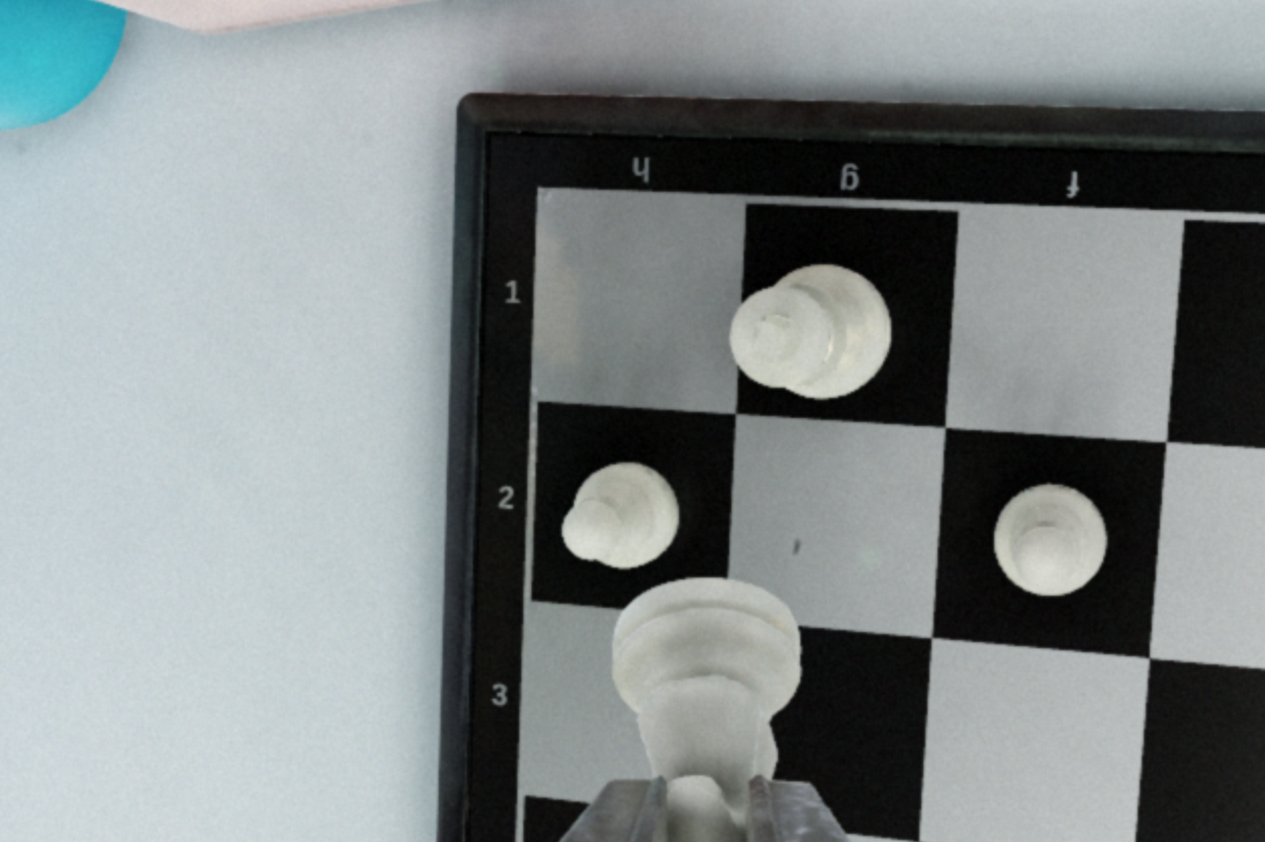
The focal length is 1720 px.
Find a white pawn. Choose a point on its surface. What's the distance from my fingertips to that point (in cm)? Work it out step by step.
Where the fingertips would meet: pixel (705, 773), depth ~ 14.1 cm
White pawn: pixel (1059, 528), depth ~ 23.6 cm
Forward = object depth - fingertip depth = 23.6 - 14.1 = 9.5 cm
Right of the fingertips ~ 4.8 cm
Down from the fingertips ~ -1.8 cm
Total distance = sqrt(forward**2 + right**2 + down**2) = sqrt(9.5**2 + 4.8**2 + (-1.8)**2) = 10.8 cm
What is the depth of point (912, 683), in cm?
26.0
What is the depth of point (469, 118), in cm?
26.6
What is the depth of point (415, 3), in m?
0.283
